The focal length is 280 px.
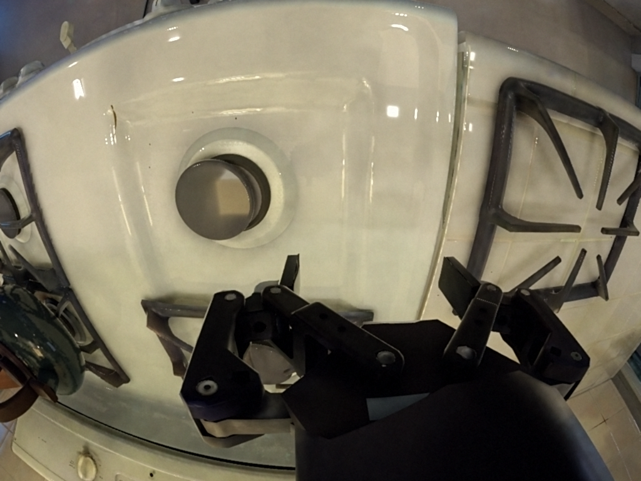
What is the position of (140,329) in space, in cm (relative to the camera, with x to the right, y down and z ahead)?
(-24.3, 12.0, 31.0)

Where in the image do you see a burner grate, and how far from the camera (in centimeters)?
(561, 102), 14.9 centimeters

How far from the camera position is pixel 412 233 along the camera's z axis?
233mm

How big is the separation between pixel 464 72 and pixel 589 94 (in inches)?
5.72

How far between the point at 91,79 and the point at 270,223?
8.85 inches

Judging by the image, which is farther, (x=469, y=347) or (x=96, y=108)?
(x=96, y=108)

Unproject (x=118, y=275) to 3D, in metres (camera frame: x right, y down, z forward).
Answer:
(-0.235, 0.041, 0.265)

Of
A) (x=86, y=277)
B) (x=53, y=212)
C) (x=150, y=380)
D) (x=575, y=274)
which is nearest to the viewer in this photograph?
(x=575, y=274)

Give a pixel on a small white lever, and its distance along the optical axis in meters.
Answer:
(71,44), 0.210 meters

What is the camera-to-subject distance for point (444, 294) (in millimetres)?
152

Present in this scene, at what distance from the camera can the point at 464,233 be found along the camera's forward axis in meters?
0.220

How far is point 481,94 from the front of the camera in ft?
0.538

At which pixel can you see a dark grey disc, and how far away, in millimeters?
(223,213), 221 millimeters

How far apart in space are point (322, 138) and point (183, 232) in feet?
0.527

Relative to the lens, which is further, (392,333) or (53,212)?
(53,212)

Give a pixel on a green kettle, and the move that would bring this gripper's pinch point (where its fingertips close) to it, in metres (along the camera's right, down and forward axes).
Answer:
(44, 349), offset (-0.403, 0.135, 0.051)

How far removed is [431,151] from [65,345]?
1.652ft

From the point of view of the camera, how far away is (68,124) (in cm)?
18.0

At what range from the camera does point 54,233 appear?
0.789 feet

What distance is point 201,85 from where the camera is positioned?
0.580ft

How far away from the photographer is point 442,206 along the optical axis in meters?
0.221
